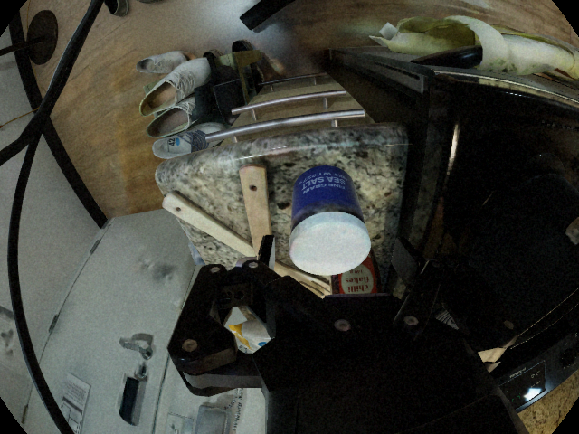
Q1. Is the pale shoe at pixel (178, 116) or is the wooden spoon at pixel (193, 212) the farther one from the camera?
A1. the pale shoe

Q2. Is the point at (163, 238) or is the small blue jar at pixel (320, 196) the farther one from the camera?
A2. the point at (163, 238)

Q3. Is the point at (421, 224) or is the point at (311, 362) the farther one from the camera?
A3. the point at (421, 224)

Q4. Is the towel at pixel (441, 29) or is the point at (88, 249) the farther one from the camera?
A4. the point at (88, 249)

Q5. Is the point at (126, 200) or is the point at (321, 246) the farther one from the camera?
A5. the point at (126, 200)

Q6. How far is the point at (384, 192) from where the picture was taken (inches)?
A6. roughly 9.4 inches

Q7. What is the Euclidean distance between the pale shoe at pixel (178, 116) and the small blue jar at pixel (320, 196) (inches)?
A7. roughly 22.0 inches

